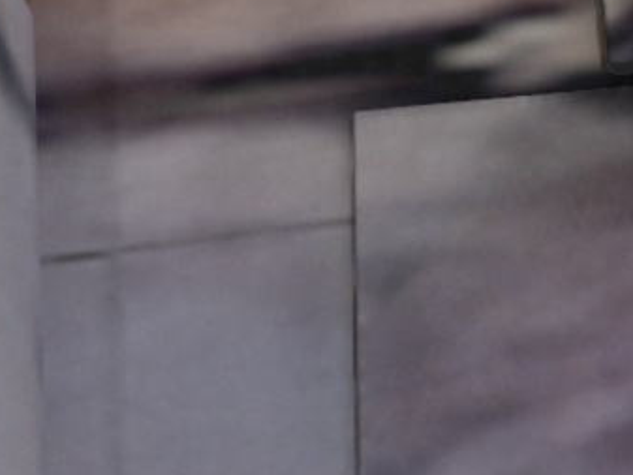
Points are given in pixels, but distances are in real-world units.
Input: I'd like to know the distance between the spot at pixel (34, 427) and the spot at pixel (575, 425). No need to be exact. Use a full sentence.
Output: The spot at pixel (34, 427) and the spot at pixel (575, 425) are 1 ft apart.
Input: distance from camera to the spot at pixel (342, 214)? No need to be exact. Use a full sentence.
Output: Relative to the camera, the spot at pixel (342, 214) sits at a depth of 10 ft.
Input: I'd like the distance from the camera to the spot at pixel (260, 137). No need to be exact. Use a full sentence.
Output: The spot at pixel (260, 137) has a depth from the camera of 10 ft.
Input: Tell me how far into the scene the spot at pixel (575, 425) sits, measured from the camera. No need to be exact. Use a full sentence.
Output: The estimated depth of the spot at pixel (575, 425) from the camera is 10 ft.
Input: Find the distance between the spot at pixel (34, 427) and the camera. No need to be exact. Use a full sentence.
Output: The estimated depth of the spot at pixel (34, 427) from the camera is 10 ft.
